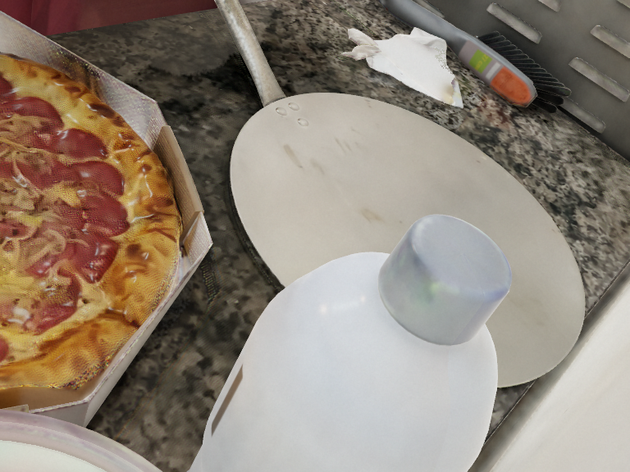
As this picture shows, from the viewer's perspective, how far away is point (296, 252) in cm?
51.6

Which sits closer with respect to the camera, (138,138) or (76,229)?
(76,229)

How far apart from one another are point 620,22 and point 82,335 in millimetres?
736

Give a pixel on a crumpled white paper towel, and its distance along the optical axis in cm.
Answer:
[433, 78], 80.9 cm

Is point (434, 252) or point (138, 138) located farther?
point (138, 138)

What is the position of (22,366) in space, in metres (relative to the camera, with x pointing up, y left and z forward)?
(-0.067, 0.149, 0.350)

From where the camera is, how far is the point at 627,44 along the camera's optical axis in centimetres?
82.3

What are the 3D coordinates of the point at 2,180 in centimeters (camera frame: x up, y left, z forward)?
(3.6, 20.6, 45.1)

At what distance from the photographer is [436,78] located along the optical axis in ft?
2.663

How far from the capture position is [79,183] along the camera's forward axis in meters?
0.472

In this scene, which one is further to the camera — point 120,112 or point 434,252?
point 120,112

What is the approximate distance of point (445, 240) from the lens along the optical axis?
0.605ft

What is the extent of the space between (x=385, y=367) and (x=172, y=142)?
35.5 centimetres

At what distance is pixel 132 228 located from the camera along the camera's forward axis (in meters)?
0.462

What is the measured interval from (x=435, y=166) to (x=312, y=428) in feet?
1.696

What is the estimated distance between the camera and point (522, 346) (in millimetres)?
544

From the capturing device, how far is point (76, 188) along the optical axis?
1.535ft

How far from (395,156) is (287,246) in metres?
0.195
